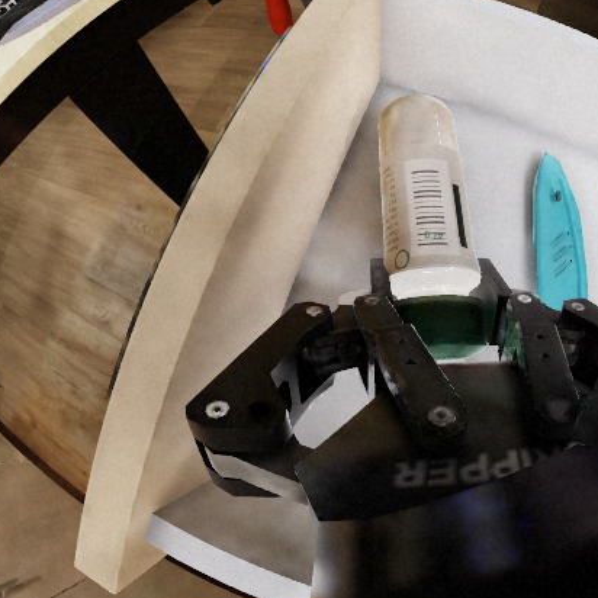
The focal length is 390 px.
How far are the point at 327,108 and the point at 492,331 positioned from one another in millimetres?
110

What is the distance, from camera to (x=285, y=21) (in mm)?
335

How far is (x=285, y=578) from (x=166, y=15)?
0.36 metres

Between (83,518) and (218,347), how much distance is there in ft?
0.25

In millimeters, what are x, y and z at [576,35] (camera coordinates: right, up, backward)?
(124, 123, -120)

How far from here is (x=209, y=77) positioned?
115.8cm

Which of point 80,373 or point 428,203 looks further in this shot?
point 80,373

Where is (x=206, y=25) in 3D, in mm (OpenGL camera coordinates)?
(-398, 1026, -1235)

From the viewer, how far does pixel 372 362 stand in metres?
0.10

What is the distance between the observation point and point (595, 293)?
164 millimetres

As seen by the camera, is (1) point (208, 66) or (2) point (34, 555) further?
(1) point (208, 66)

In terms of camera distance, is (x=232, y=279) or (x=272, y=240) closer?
(x=232, y=279)

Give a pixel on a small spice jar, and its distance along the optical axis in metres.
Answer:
(414, 125), 0.150 metres

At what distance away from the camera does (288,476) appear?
78 millimetres

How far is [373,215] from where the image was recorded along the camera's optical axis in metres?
0.19

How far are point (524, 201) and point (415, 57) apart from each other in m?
0.10

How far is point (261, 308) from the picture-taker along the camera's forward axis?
16.2cm

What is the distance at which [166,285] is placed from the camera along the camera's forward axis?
0.363 feet
